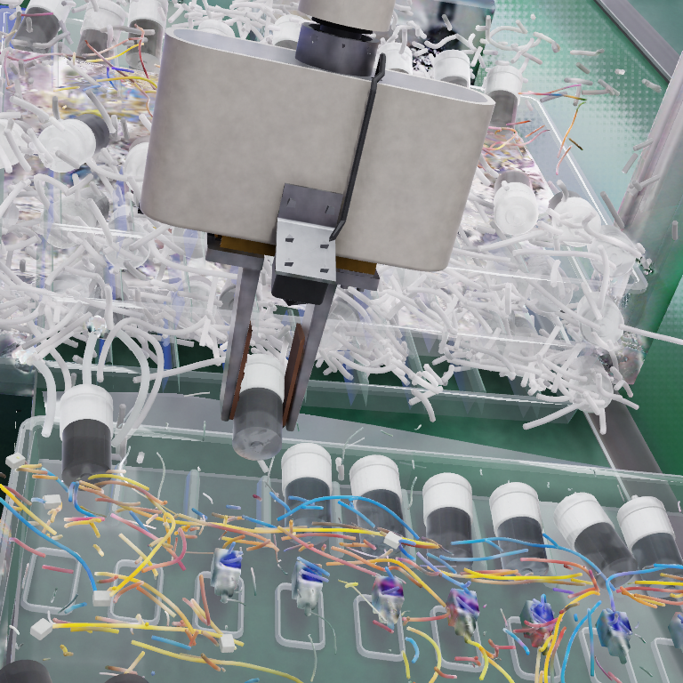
> What distance is the point at [315, 237] from the camera at? Roughly is fine.
57 centimetres
> Tell me the distance between the camera and the cylinder near [264, 414]. Roughly is fine.
61 centimetres
> what is distance of the point at [309, 242] to the camera
Roughly is fine.
56 centimetres
> Would you say the point at [74, 419] lies more than 30 centimetres from where the camera is?
Yes
> More than 24 centimetres between the camera and the point at [364, 283]?
Yes
> Compute the depth of the point at [448, 511] in camera coordinates. Roughly is fine.
67 centimetres
> What depth does the camera see the point at [180, 180] at? Roughly is fine.
56 centimetres
> Measure the cylinder near [264, 414] to the point at [364, 283], straight line. Roughly is fine.
8 centimetres
